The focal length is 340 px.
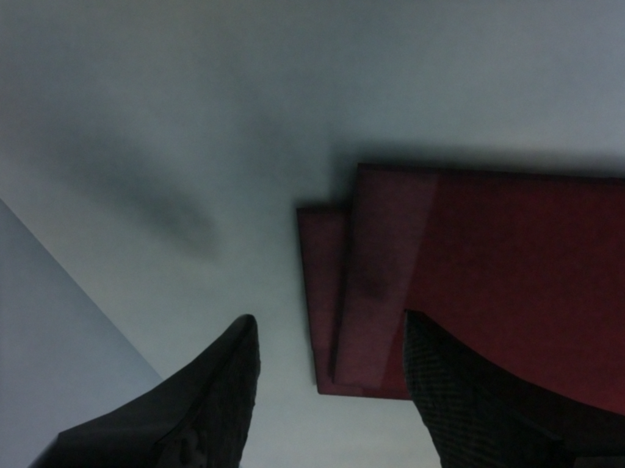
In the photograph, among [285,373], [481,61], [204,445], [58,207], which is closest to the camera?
[204,445]

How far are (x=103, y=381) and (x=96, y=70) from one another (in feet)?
0.451

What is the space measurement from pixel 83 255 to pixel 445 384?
0.470 feet

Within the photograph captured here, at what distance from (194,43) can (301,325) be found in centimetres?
11.8

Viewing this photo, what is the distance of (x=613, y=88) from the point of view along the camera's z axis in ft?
0.300

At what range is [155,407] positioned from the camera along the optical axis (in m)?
0.067

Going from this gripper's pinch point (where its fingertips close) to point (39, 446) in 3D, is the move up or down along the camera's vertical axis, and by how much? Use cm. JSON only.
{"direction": "down", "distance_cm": 4.7}

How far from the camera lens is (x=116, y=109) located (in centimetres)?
10.5

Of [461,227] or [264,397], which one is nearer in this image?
[461,227]

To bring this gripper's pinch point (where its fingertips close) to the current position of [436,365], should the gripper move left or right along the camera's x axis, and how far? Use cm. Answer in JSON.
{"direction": "right", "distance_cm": 2.4}

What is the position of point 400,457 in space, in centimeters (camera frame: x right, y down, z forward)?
(6.0, 15.2, 23.3)

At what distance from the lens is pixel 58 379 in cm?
14.1

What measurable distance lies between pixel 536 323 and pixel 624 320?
30 millimetres

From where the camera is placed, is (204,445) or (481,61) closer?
(204,445)

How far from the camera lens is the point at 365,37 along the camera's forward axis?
89 millimetres

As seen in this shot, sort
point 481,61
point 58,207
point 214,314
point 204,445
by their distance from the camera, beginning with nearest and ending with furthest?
point 204,445, point 481,61, point 58,207, point 214,314

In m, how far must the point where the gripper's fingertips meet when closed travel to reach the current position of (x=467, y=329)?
0.057

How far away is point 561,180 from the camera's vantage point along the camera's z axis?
0.324ft

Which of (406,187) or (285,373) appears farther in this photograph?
(285,373)

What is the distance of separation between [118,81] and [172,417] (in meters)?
0.092

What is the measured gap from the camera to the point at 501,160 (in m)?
0.105

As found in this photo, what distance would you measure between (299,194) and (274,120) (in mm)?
26

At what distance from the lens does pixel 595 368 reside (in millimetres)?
147

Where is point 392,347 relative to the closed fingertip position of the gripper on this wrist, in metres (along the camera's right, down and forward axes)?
(0.027, 0.015, 0.026)

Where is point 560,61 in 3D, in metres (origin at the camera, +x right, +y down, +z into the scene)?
(0.064, -0.045, 0.089)

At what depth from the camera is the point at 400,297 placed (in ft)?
0.426

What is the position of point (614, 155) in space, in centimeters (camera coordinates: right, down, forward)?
(9.0, -2.4, 10.2)
